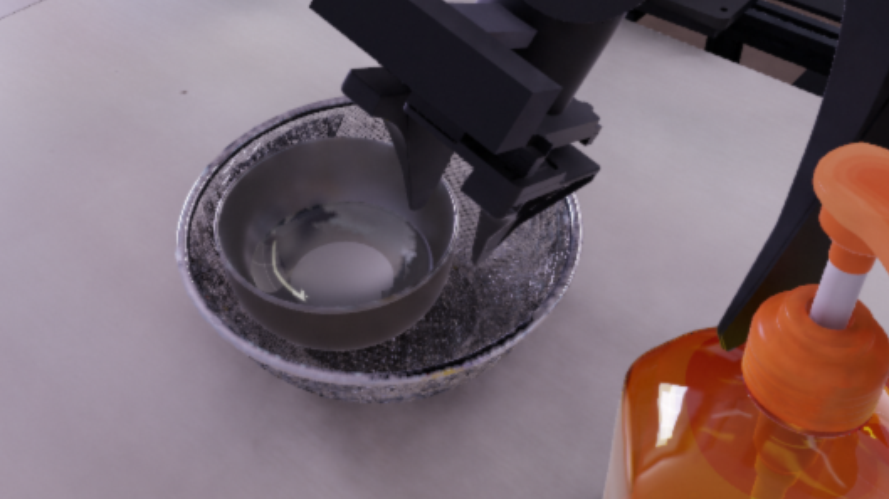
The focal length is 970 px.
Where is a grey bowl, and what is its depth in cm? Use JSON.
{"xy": [276, 234], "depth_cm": 57.5}
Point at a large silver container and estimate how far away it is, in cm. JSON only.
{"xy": [486, 355], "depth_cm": 45.2}
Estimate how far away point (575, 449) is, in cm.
50.1
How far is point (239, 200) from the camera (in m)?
0.557
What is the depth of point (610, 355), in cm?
54.7
